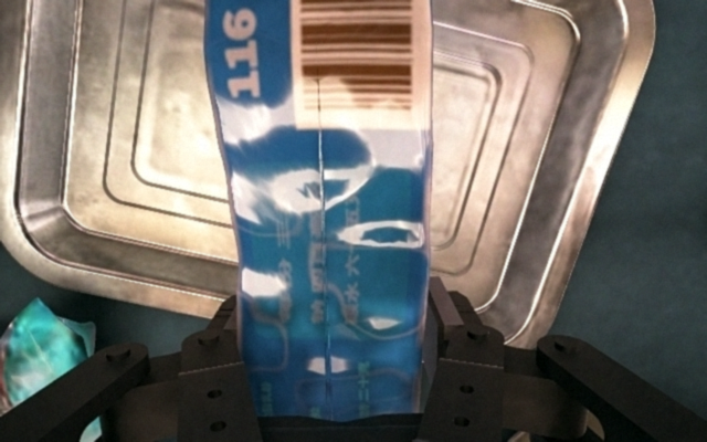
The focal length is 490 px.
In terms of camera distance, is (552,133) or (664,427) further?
(552,133)

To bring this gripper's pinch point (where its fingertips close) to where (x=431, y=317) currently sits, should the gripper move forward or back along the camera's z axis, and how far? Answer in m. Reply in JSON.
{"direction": "back", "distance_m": 0.024}

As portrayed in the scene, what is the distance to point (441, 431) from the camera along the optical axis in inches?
2.89

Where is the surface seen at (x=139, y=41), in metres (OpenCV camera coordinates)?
(-0.089, -0.075, 0.202)

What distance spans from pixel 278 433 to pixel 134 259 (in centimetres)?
16.0

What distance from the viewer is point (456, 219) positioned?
0.22m

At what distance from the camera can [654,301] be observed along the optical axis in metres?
0.24

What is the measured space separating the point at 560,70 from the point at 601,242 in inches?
3.25

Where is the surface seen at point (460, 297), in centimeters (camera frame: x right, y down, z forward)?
(3.2, 2.3, 14.6)

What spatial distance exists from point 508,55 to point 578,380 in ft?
0.50

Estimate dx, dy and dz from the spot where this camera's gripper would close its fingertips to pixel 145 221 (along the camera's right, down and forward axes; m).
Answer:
(-0.092, -0.029, 0.067)

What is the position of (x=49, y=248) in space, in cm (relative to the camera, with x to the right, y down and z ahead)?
(-13.0, 1.2, 20.8)

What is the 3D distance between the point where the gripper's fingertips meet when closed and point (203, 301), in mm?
85

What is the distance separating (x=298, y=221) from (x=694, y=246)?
0.21 meters

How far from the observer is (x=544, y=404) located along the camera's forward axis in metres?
0.11

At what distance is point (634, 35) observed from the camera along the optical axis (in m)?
0.19

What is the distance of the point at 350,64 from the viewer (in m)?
0.09

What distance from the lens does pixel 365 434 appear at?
82 millimetres

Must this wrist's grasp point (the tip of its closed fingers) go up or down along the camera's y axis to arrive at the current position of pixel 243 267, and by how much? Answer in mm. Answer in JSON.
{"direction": "up", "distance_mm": 18}

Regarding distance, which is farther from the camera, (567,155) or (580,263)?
(580,263)

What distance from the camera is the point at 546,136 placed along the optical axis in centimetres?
21.5

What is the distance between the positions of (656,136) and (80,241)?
0.26 meters

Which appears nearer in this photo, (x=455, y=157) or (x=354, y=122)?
(x=354, y=122)

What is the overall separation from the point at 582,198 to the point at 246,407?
17.2cm

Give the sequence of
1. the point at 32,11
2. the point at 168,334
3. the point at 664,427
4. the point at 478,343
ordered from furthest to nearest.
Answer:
the point at 168,334 → the point at 32,11 → the point at 478,343 → the point at 664,427

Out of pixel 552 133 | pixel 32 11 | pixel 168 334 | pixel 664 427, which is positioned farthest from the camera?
pixel 168 334

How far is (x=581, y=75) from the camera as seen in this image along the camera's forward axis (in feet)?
0.67
